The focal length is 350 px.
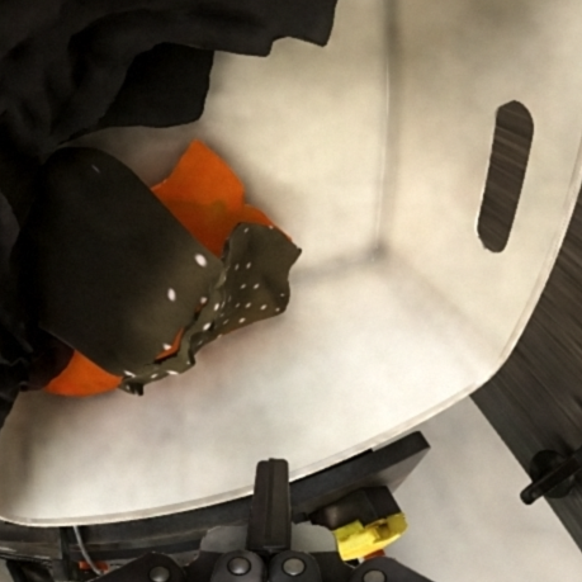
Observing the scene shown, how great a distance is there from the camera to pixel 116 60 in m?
0.111

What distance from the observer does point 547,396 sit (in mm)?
388

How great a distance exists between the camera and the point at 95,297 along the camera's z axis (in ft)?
0.530

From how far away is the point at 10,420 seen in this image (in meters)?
0.206

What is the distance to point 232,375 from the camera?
0.261 m

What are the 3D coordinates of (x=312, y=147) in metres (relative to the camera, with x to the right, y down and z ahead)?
(0.016, -0.106, 0.246)

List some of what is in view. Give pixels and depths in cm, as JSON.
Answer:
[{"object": "dark green dotted cloth", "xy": [91, 208], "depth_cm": 16.1}]

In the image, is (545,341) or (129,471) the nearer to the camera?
(129,471)

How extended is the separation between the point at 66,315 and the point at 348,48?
25.0cm

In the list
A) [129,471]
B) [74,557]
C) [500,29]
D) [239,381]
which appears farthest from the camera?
[74,557]

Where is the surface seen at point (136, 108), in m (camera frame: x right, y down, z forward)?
(-0.084, -0.095, 0.157)

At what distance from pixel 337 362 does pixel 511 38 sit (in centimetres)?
24.4

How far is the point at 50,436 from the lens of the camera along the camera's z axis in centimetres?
21.5

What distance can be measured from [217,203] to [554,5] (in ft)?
0.756

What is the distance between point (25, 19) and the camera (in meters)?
0.082

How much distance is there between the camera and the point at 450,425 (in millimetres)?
957

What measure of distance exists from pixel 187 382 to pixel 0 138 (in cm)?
20.6

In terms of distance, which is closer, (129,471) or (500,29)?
(500,29)
